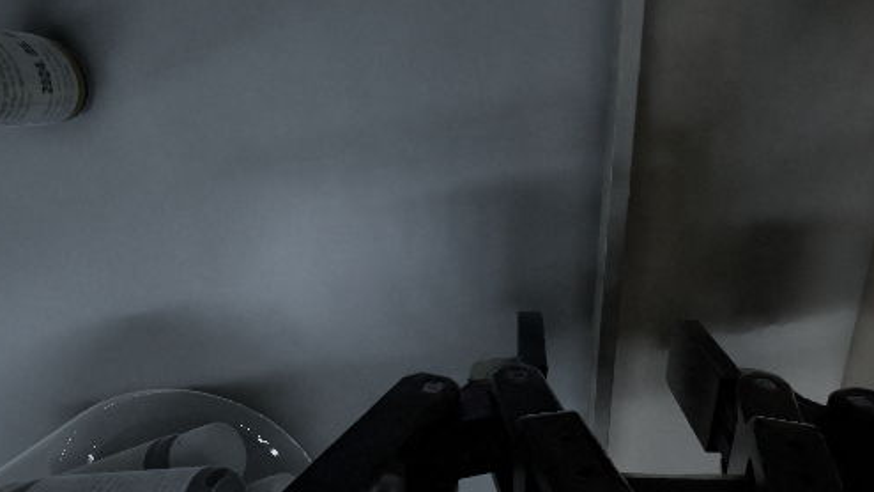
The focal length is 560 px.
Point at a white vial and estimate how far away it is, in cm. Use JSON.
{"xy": [11, 64], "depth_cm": 13.6}
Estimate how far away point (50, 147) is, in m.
0.168
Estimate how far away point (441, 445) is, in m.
0.119
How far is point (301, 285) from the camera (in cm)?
18.3
